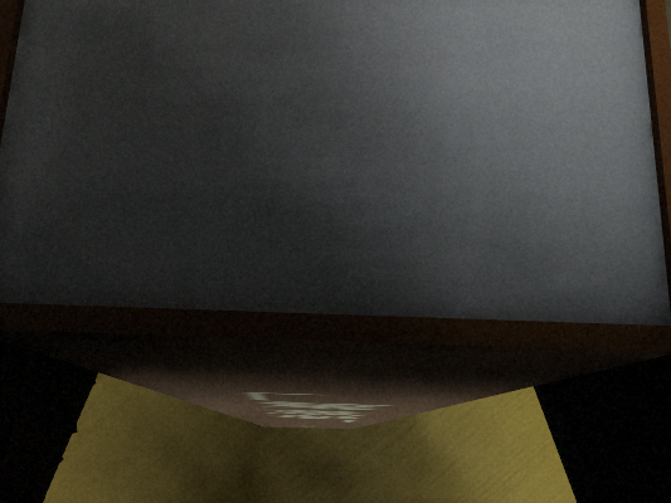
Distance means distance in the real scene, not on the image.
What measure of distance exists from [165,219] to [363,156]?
1.2 centimetres

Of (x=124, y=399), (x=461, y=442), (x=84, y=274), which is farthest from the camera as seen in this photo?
(x=461, y=442)

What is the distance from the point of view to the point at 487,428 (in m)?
0.42

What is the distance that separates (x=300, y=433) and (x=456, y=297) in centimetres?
38.2

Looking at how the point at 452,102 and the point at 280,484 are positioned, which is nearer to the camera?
the point at 452,102

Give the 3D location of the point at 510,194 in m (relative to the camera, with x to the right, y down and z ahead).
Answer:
(0.010, -0.003, 0.040)

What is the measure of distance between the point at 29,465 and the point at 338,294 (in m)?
0.03

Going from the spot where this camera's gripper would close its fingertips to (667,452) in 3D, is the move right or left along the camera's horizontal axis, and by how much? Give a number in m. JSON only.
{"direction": "right", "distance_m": 0.021}

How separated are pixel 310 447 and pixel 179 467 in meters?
0.07

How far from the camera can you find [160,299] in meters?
0.04

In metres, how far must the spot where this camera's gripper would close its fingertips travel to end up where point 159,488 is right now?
0.36

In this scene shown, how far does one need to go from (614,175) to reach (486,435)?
1.327 ft

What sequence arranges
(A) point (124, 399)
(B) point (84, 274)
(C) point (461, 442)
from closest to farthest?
(B) point (84, 274) → (A) point (124, 399) → (C) point (461, 442)

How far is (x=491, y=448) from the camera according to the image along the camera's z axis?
42.1 cm

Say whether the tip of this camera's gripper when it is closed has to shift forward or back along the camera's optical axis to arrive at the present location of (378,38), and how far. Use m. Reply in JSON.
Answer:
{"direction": "back", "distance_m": 0.036}

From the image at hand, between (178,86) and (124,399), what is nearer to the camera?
(178,86)

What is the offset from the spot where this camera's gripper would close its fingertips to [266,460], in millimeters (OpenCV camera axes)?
(-39, 132, 323)

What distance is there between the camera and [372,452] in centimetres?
41.0

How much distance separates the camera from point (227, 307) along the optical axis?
1.47 inches

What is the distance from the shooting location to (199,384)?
0.224 feet

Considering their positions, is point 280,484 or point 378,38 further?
point 280,484

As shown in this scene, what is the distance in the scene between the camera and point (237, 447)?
0.40 metres

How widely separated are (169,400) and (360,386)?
1.144 ft

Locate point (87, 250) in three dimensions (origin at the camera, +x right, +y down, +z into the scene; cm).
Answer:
(-1.3, 0.0, 3.8)

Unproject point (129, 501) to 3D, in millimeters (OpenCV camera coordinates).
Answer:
(-116, 141, 391)

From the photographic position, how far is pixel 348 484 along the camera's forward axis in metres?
0.41

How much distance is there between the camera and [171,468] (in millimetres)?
394
